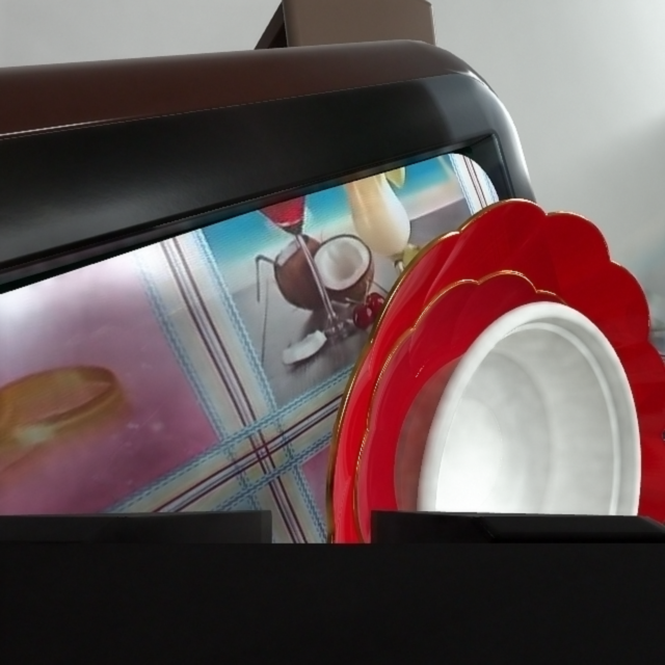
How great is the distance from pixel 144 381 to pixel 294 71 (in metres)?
0.129

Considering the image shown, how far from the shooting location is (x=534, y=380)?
0.194 m

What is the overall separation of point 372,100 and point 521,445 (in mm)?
177

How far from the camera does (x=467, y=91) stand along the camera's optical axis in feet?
0.630

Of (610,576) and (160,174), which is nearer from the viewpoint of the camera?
(610,576)

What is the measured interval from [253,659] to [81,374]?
10.6 cm

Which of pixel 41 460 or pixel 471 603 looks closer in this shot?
pixel 471 603

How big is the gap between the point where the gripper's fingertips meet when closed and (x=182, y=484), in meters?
0.048

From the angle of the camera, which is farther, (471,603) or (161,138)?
(161,138)

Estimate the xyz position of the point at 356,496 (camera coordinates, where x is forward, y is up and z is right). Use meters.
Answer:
(0.129, -0.052, 0.008)

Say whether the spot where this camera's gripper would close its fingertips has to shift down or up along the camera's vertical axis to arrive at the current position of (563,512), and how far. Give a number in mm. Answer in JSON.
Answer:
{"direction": "down", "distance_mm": 32}

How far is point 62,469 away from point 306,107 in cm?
13.9

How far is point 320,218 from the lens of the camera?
149 millimetres

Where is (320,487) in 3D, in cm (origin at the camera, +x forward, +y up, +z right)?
(15.3, -5.9, -0.5)

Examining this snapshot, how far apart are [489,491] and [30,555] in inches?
7.91

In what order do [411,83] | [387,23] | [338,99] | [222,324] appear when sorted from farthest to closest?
[387,23]
[411,83]
[338,99]
[222,324]

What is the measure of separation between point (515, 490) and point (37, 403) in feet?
0.671

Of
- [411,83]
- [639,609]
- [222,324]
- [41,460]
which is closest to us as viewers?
[639,609]

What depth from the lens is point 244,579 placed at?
29mm

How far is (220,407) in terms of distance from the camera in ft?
0.424

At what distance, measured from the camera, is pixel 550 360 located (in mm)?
183

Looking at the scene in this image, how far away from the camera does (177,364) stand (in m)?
0.122

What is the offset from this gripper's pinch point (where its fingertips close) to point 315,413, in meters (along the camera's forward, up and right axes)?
(0.045, 0.023, -0.003)

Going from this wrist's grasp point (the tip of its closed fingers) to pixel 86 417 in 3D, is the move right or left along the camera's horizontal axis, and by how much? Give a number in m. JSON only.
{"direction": "left", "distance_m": 0.064}

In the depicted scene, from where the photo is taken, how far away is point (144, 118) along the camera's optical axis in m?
0.121

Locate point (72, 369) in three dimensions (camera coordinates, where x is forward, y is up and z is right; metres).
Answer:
(0.107, -0.010, -0.070)

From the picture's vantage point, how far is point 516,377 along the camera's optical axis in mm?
197
